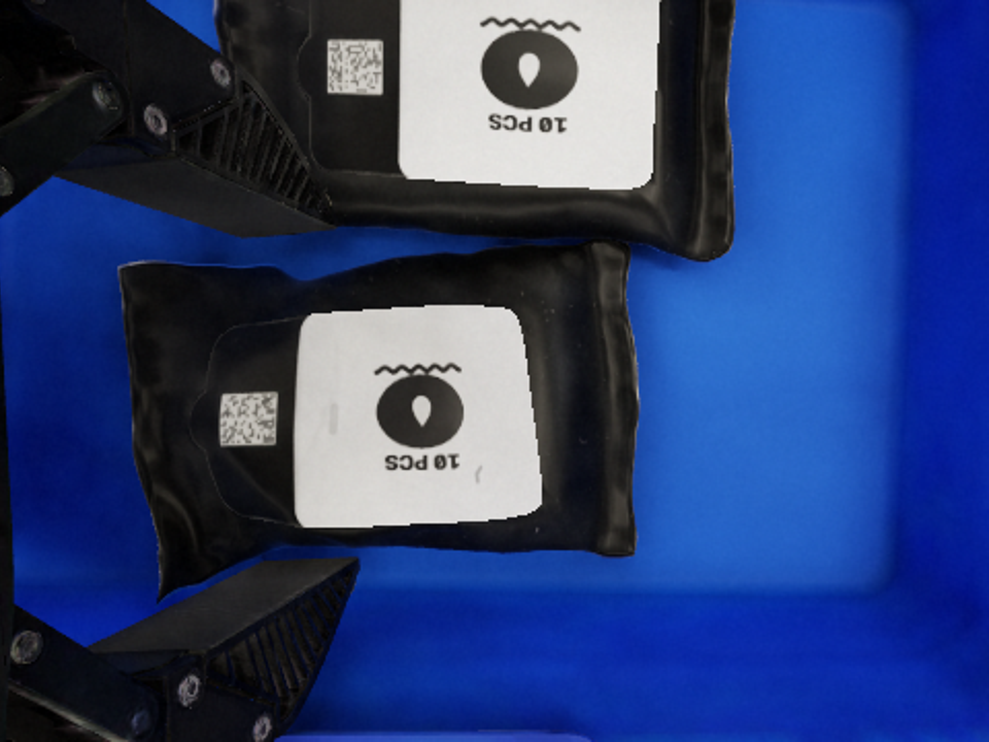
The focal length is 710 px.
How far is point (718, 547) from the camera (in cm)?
22.1
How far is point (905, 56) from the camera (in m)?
0.220
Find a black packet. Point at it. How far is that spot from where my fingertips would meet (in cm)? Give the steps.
Where the fingertips would meet: pixel (327, 394), depth ≈ 19.5 cm
Black packet: pixel (462, 405), depth ≈ 18.0 cm
Ahead = object depth − fingertip depth = 18.0 − 19.5 = -1.5 cm
Right of the fingertips ≈ 3.9 cm
Down from the fingertips ≈ 0.2 cm
Total distance = √(ahead² + right² + down²) = √((-1.5)² + 3.9² + 0.2²) = 4.2 cm
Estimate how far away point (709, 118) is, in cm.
19.7
